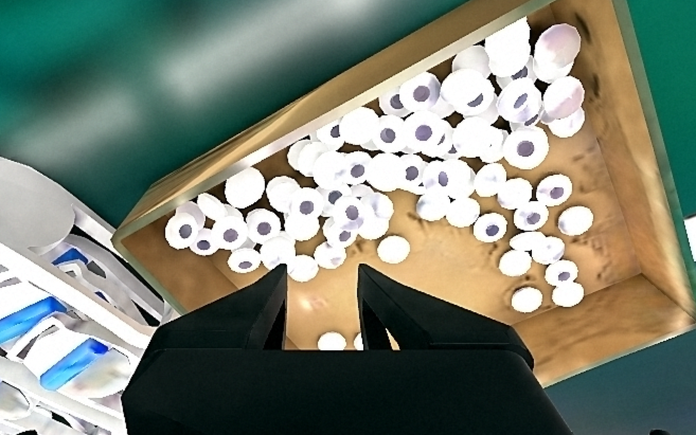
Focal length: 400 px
Tell me how far into the scene the spot at (102, 57) sits, measured from the camera. [cm] No need to be exact. Leave out the unit.
19
At what distance from the camera does the spot at (349, 324) appear, in cm? No need to be exact. Leave out the unit.
28
Give me the range from the camera to the buckle located at (1, 388). [cm] No need to be exact. Leave out the unit.
22
quick check: the spot at (59, 430) or the spot at (638, 412) closer to cam?
spot at (59, 430)
